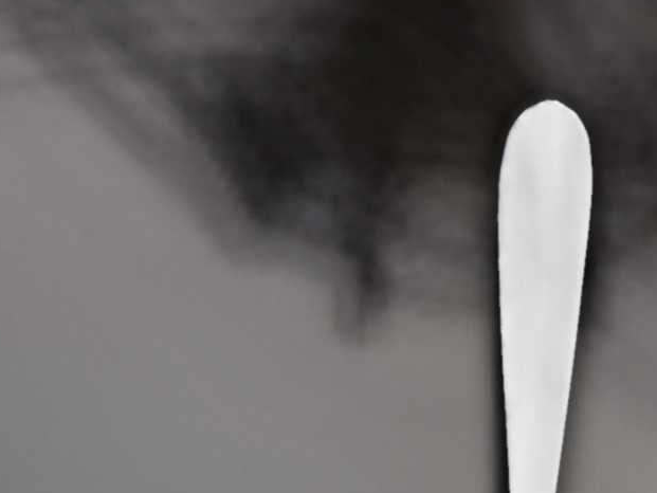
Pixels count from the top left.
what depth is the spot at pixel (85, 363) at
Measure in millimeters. around 213 mm
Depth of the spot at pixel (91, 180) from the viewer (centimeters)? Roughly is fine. around 20 cm
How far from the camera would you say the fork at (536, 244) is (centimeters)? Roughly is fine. around 20 cm
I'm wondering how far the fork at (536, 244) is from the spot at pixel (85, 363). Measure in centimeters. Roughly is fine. around 8 cm
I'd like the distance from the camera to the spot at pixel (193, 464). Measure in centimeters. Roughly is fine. around 22 cm
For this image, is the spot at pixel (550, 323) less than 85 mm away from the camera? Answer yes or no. no
